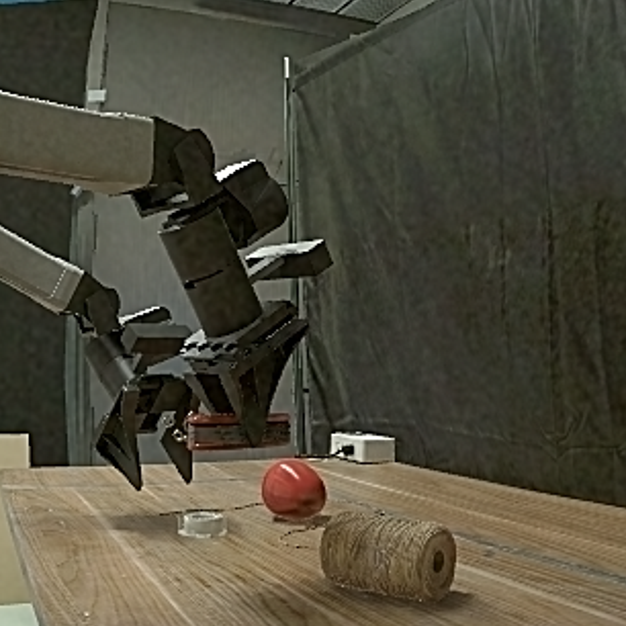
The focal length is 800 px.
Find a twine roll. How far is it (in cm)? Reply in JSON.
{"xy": [420, 565], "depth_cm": 60.9}
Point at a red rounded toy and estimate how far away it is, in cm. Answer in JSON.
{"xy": [291, 481], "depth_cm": 95.5}
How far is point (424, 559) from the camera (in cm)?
61.3
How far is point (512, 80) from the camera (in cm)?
121.3
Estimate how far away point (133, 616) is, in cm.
57.6
